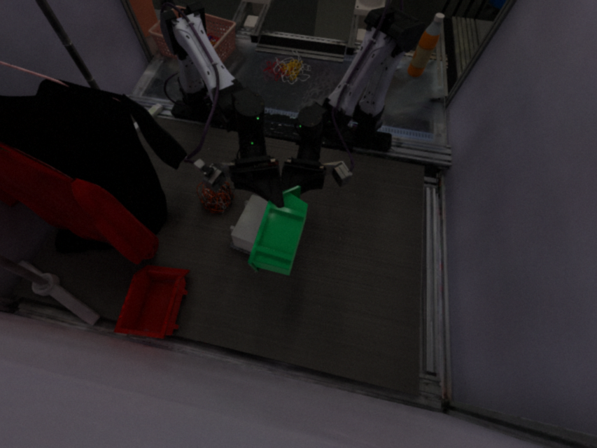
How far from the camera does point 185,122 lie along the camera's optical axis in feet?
3.397

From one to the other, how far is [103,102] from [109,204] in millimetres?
227

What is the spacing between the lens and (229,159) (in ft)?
3.186

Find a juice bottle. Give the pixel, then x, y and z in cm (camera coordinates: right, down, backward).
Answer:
(418, 64), at (46.7, -62.4, -113.2)

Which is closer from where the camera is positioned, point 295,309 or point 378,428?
point 378,428

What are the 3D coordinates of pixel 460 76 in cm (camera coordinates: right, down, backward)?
(58.1, -52.9, -104.9)

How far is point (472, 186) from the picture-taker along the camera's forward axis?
84.9 centimetres

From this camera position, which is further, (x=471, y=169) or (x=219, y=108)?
(x=471, y=169)

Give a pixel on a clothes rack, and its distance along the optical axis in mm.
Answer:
(29, 271), 670 mm

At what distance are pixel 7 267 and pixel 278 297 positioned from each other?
2.061ft

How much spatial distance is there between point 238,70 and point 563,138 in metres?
1.074

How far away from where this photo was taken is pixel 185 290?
2.462ft

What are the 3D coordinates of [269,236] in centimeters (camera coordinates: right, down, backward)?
(-5.9, 2.5, -55.6)

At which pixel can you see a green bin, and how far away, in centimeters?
(274, 247), 55.0 centimeters

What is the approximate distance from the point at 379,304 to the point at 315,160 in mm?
425

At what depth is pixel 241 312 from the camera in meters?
0.756

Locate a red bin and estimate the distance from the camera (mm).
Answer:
(166, 286), 772 mm

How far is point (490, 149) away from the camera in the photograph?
2.618ft

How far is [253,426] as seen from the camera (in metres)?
0.167

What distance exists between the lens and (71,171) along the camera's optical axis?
0.742 m
